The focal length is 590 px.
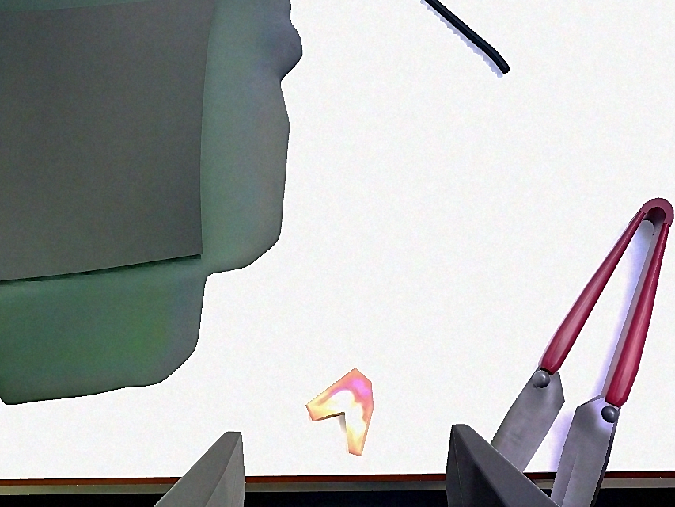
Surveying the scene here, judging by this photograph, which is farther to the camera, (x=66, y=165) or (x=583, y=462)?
(x=66, y=165)

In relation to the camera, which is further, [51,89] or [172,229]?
[51,89]

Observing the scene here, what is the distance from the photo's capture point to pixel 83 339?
0.562 ft

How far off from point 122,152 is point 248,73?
0.165 ft

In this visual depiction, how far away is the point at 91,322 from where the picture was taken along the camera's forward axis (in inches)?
6.84

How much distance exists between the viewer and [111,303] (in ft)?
0.578

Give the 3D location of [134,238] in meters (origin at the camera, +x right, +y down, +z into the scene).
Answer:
(-0.061, -0.004, 0.178)

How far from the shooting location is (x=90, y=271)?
17.9cm

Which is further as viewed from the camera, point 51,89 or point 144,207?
point 51,89

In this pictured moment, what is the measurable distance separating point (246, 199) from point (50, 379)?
0.076m

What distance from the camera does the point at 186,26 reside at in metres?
0.213

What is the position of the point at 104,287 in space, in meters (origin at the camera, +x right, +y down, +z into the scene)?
(-0.070, 0.010, 0.178)

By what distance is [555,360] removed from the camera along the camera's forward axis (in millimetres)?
153

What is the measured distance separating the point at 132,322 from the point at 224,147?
60 millimetres

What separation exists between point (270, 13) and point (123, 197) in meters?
0.092

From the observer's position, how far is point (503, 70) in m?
0.203

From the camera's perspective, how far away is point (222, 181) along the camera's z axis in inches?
7.23
